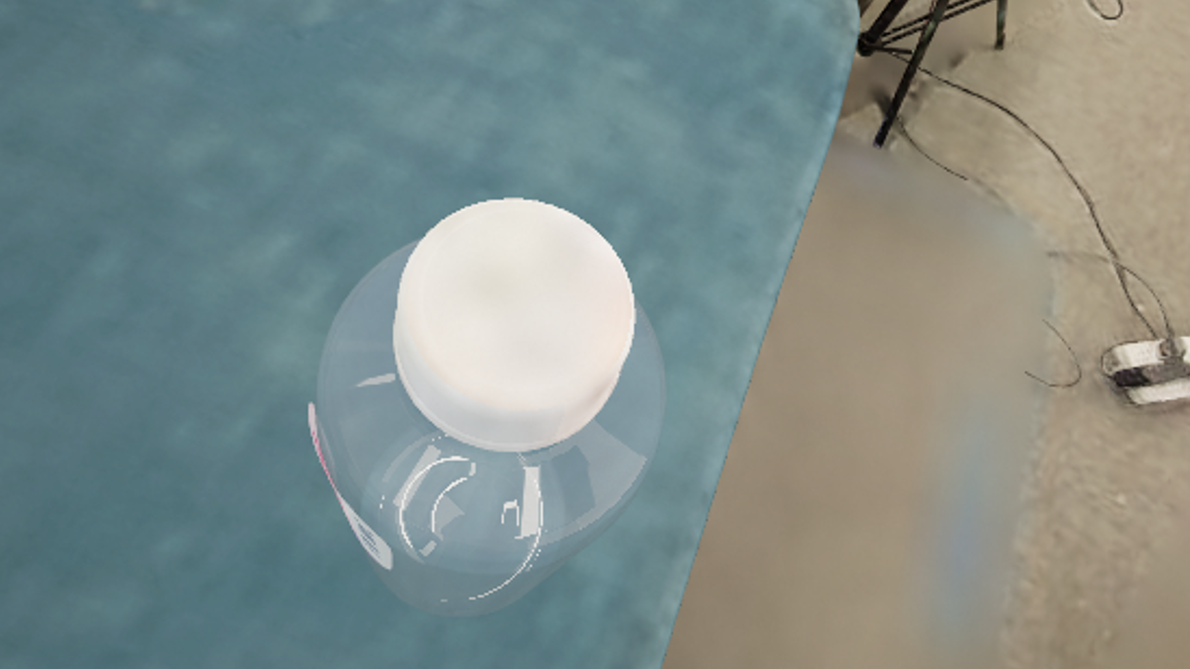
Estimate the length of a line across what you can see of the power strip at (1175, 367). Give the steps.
Real size ~ 8.9 cm
Edge pixels: (1172, 339), (1180, 397)
Size in pixels = sqrt((1180 - 1172)**2 + (397 - 339)**2) = 59 px
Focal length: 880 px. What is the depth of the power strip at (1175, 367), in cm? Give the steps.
Depth = focal length * real size / size in pixels = 880 * 8.9 / 59 = 132.7 cm
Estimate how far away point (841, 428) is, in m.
1.18
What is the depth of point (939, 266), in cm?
132.4
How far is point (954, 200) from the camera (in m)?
1.38
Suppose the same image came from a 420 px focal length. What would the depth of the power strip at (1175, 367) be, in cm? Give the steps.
Depth = focal length * real size / size in pixels = 420 * 8.9 / 59 = 63.4 cm
